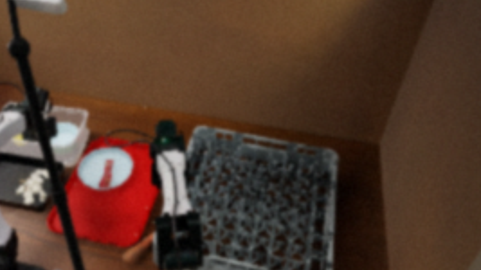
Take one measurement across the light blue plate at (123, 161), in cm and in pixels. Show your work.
Physical size ≈ 18.3 cm
Edge pixels: (77, 169), (131, 169)
Apparent size = 131 - 77 = 54 px
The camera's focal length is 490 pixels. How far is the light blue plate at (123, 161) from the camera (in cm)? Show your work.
Depth = focal length * physical size / apparent size = 490 * 18.3 / 54 = 166.1 cm
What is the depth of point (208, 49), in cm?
170.0
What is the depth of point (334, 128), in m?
1.79
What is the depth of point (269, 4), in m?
1.54
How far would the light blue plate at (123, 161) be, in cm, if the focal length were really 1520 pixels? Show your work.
Depth = focal length * physical size / apparent size = 1520 * 18.3 / 54 = 515.1 cm
